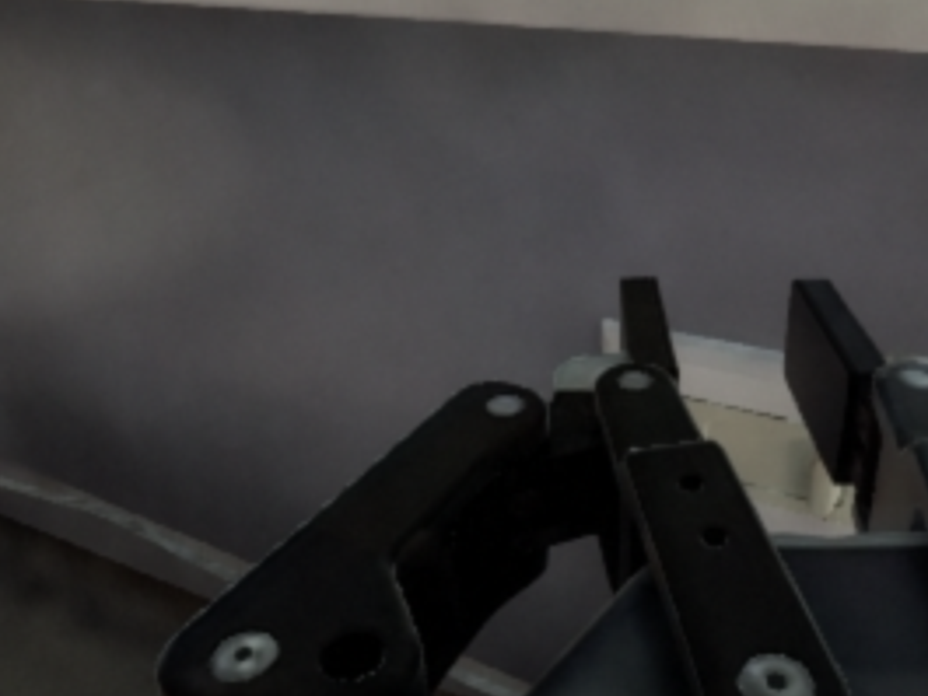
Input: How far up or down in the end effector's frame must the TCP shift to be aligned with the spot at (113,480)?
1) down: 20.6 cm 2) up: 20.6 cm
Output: 1
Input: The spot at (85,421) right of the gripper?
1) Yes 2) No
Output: 2
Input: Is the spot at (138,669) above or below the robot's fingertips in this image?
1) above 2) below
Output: 2
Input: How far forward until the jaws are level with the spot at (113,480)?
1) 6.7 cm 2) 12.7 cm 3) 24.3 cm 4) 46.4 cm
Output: 3
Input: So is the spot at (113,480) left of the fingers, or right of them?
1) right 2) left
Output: 2
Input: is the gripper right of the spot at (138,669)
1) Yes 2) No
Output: 1
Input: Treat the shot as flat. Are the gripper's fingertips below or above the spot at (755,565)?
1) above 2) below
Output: 1
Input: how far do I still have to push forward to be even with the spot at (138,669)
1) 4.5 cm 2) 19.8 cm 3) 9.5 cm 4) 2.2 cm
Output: 2
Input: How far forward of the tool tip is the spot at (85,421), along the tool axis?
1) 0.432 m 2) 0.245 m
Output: 2
